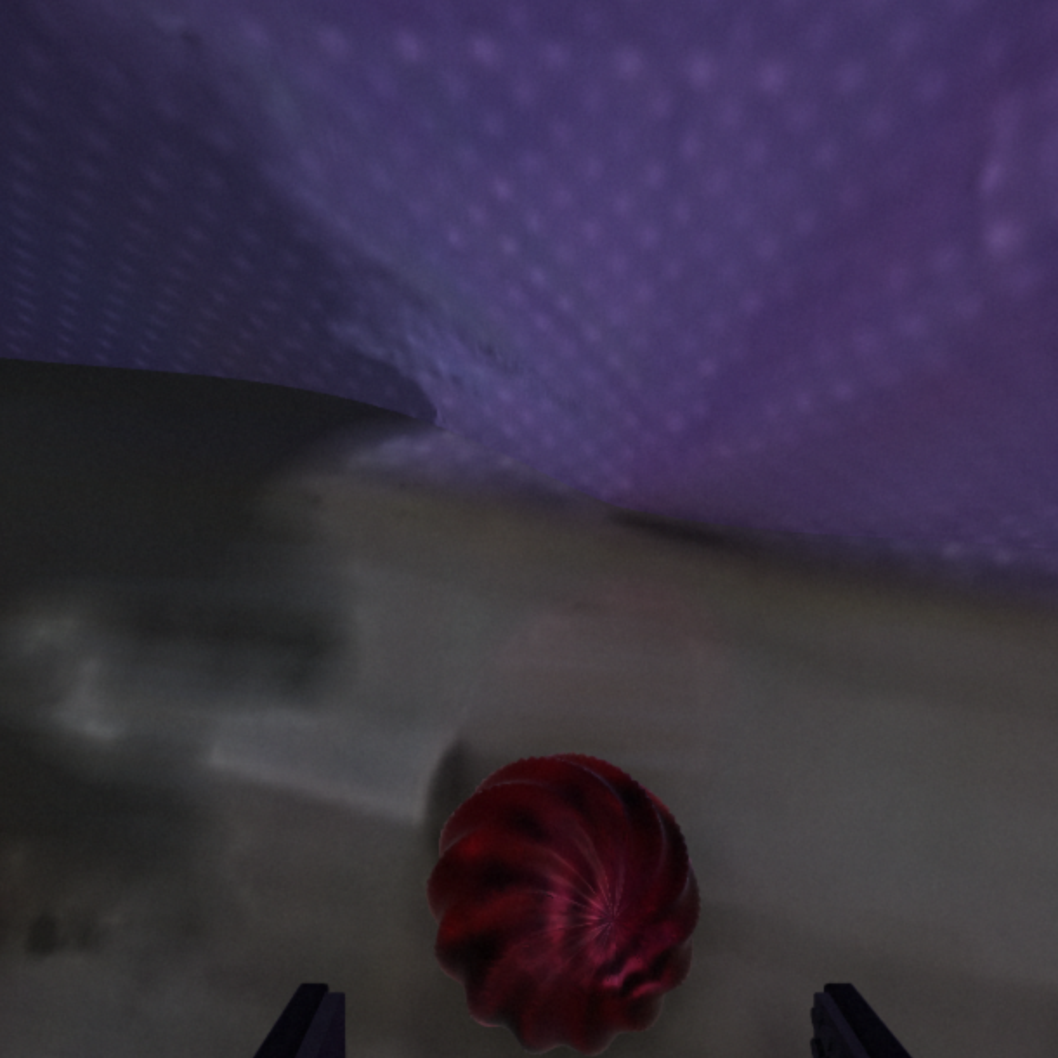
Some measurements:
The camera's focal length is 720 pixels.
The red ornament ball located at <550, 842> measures 5.6 centimeters across.
